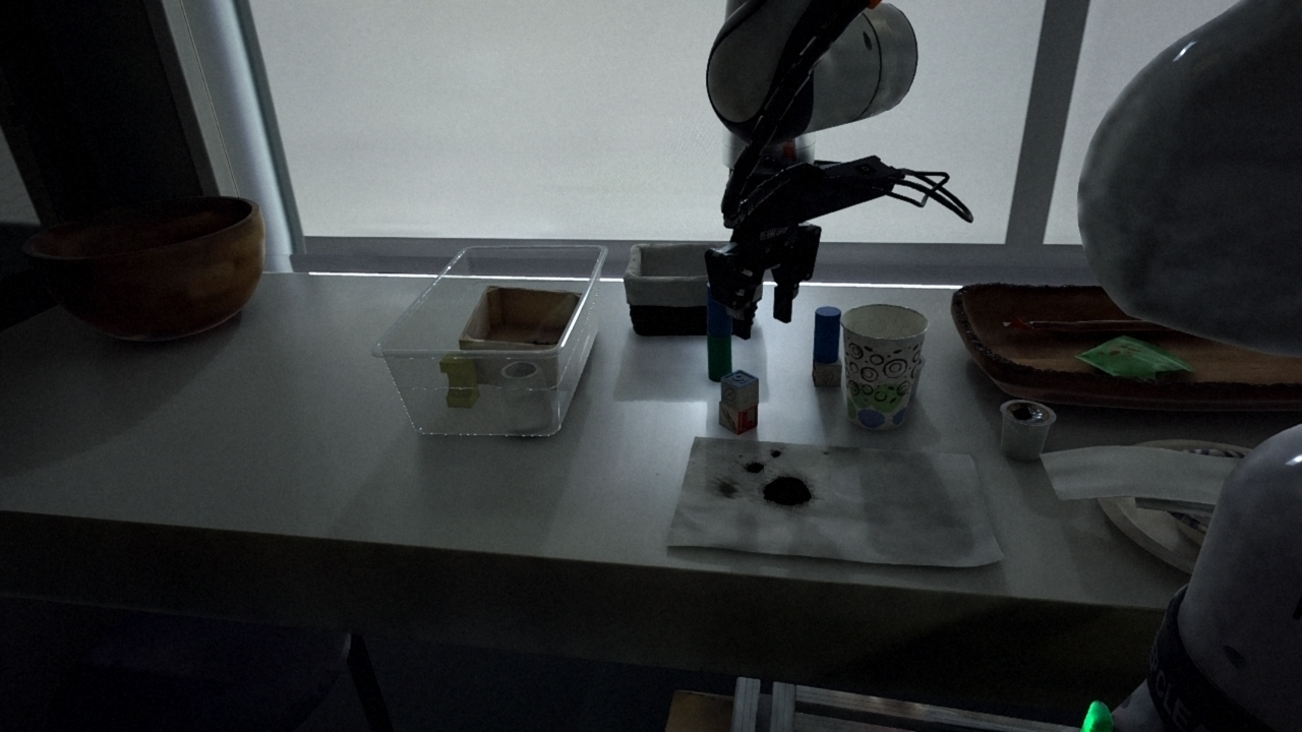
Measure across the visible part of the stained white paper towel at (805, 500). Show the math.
Real span ≈ 27.4 cm
Endpoints: (680, 492), (986, 512)
Apparent span = √((986 - 680)² + (512 - 492)²) = 307 px
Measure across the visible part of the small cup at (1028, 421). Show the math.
Real span ≈ 6.0 cm
Endpoints: (1028, 400), (1028, 460)
Apparent span = 460 - 400 = 60 px
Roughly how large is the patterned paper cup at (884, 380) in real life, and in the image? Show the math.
Real span ≈ 13.4 cm
Endpoints: (884, 304), (884, 430)
Apparent span = 430 - 304 = 126 px
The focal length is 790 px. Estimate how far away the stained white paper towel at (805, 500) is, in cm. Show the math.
Distance = focal length × real span / apparent span = 790 × 27.4 / 307 = 70.5 cm
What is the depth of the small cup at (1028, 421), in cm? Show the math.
Distance = focal length × real span / apparent span = 790 × 6.0 / 60 = 79.0 cm
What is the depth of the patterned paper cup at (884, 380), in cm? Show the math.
Distance = focal length × real span / apparent span = 790 × 13.4 / 126 = 84.0 cm
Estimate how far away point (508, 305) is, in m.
1.029
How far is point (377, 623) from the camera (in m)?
0.766
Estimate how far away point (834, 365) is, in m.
0.914
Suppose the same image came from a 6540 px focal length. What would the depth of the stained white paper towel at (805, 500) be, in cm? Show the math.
Distance = focal length × real span / apparent span = 6540 × 27.4 / 307 = 583.7 cm
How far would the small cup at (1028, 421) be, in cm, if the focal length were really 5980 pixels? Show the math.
Distance = focal length × real span / apparent span = 5980 × 6.0 / 60 = 598.0 cm
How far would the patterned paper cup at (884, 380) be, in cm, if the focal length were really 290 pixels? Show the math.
Distance = focal length × real span / apparent span = 290 × 13.4 / 126 = 30.8 cm
